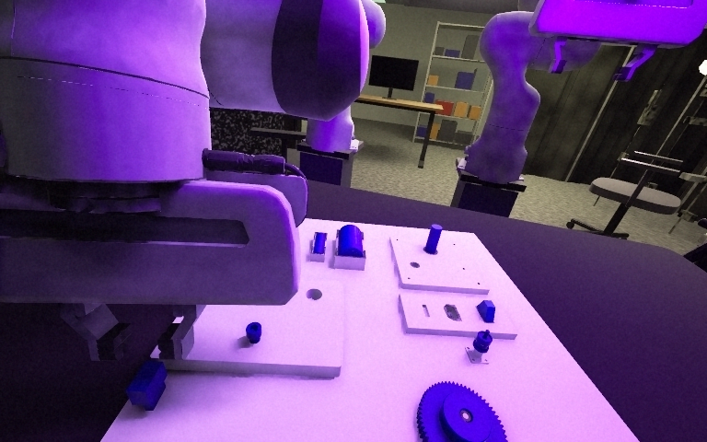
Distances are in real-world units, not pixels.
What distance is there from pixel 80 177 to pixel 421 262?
0.339 meters

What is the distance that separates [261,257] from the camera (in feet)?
0.529

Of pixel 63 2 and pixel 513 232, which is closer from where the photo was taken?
pixel 63 2

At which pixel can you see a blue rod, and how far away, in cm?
(437, 231), 37.9 cm

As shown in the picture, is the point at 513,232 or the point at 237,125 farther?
the point at 237,125

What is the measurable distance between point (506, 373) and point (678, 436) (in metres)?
0.135

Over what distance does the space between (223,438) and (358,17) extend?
29.4cm

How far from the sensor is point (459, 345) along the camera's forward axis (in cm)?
27.2

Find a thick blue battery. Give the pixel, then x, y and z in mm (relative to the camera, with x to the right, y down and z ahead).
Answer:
(347, 243), at (-8, 29, 351)

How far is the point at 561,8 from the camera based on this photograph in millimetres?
381

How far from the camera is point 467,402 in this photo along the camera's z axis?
20.3cm

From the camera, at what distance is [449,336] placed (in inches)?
11.04

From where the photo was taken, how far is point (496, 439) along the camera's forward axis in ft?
0.633

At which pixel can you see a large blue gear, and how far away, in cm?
(486, 425), 19.0 cm

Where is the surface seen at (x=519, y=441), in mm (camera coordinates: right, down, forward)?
(122, 162, 203)

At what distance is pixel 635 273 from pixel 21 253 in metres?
0.700

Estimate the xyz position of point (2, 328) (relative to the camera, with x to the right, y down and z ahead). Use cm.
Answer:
(-30.9, 9.4, 24.2)

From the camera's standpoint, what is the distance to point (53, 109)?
4.32 inches

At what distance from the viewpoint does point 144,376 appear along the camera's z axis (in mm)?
188

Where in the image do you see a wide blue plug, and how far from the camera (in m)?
(151, 385), 0.186 m

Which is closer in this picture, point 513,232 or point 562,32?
point 562,32
